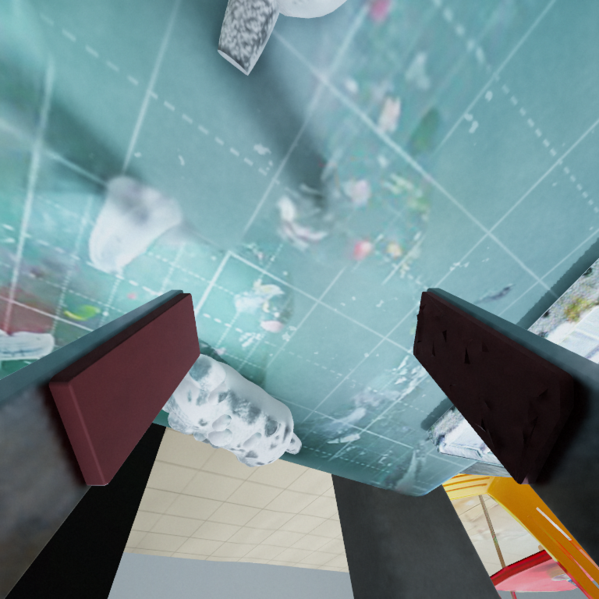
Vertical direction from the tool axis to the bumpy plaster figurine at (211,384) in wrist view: Down.
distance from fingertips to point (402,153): 8.2 centimeters.
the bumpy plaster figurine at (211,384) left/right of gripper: Left.
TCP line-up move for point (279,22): Left 0.8 centimeters, up 9.1 centimeters.
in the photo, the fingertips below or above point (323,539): Above.
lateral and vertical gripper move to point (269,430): Left 2.0 centimeters, down 8.9 centimeters.
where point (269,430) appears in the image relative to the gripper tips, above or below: Below.
